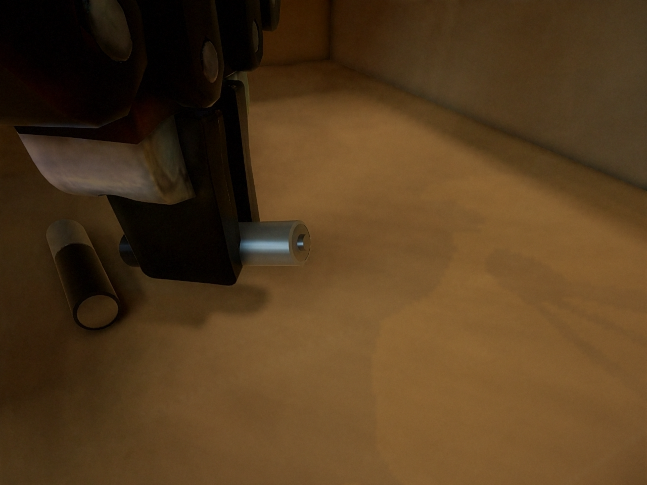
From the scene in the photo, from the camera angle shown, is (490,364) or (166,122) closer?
(166,122)

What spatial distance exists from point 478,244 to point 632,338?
1.83 inches

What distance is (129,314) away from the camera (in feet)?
0.301

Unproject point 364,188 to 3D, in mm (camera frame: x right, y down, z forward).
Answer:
(18, -23, 145)

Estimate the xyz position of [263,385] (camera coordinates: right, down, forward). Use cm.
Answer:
(-1.4, 3.3, 7.7)

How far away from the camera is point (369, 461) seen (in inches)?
2.57

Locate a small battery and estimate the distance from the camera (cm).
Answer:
(273, 248), 7.1 cm

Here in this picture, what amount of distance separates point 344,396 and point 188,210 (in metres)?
0.052

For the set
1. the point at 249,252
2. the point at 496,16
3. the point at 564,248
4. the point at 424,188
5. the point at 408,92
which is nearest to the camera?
the point at 249,252

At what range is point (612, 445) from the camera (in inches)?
2.68

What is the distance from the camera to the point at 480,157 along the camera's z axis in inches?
6.70

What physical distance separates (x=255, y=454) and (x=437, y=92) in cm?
24.1

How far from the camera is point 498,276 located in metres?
0.105

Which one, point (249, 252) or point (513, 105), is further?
point (513, 105)

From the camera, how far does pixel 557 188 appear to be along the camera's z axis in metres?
0.147

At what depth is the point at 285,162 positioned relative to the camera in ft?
0.536

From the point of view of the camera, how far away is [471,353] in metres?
0.084

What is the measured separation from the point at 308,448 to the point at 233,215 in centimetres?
4.9
